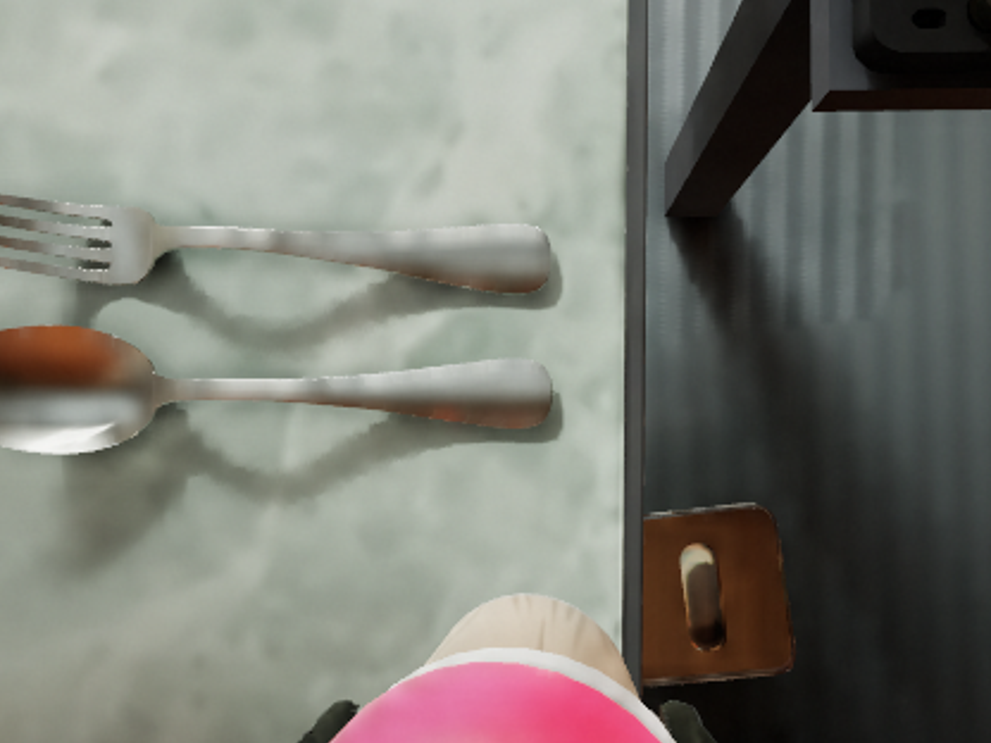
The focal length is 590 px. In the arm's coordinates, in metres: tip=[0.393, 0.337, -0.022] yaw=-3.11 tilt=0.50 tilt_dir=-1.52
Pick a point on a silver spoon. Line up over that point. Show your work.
Silver spoon: pixel (5, 389)
Going straight down, the gripper lands at: (515, 652)
Error right in the picture ≈ -0.160 m
Error up in the picture ≈ 0.063 m
Picture right, in the arm's axes = (cos(yaw), sin(yaw)) = (cos(-3.11), sin(-3.11)) = (-1.000, -0.032)
Picture up, in the arm's axes = (-sin(yaw), cos(yaw)) = (0.032, -1.000)
Move = error right × picture right + error up × picture up = -0.160 × (-1.000, -0.032) + 0.063 × (0.032, -1.000) = (0.162, -0.058) m
Goal = tip + move = (0.393, 0.337) + (0.162, -0.058) = (0.555, 0.279) m
Distance to move = √(0.162² + (-0.058)²) = 0.172 m
Lined up already (within 0.02 m)? 0.172 ≥ 0.02, so no
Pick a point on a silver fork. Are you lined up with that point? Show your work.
Silver fork: pixel (496, 248)
Going straight down, the gripper lands at: (515, 652)
Error right in the picture ≈ -0.008 m
Error up in the picture ≈ 0.109 m
Picture right, in the arm's axes = (cos(yaw), sin(yaw)) = (cos(-3.11), sin(-3.11)) = (-1.000, -0.032)
Picture up, in the arm's axes = (-sin(yaw), cos(yaw)) = (0.032, -1.000)
Move = error right × picture right + error up × picture up = -0.008 × (-1.000, -0.032) + 0.109 × (0.032, -1.000) = (0.011, -0.109) m
Goal = tip + move = (0.393, 0.337) + (0.011, -0.109) = (0.404, 0.228) m
Distance to move = √(0.011² + (-0.109)²) = 0.110 m
Lined up (within 0.02 m)? 0.110 ≥ 0.02, so no
